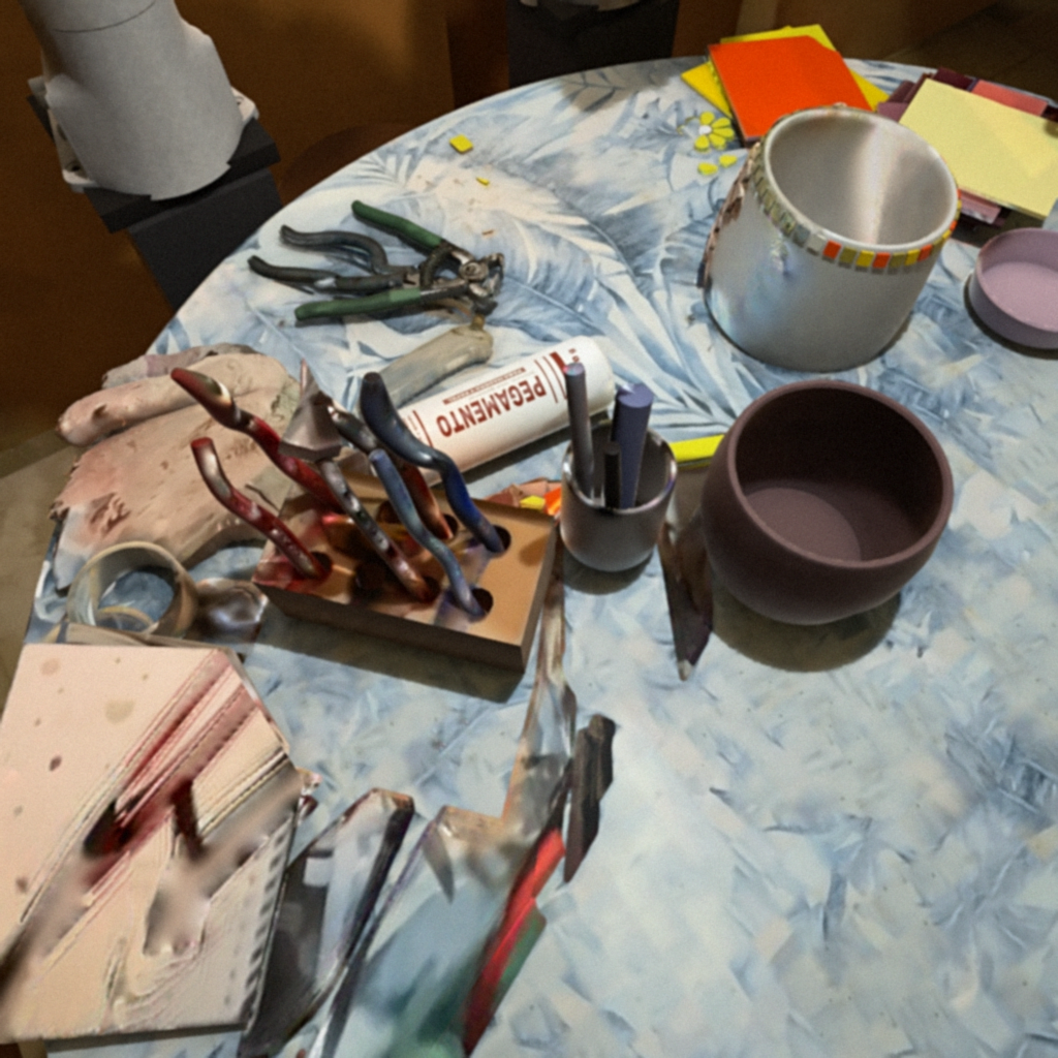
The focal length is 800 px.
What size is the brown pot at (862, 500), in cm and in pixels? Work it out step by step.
Real size ≈ 15.4 cm
Opposite edges: (766, 616), (879, 391)
Apparent size = √((879 - 766)² + (616 - 391)²) = 252 px
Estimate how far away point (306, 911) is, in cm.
46.3
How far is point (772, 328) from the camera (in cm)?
61.2
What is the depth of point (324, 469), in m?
0.427
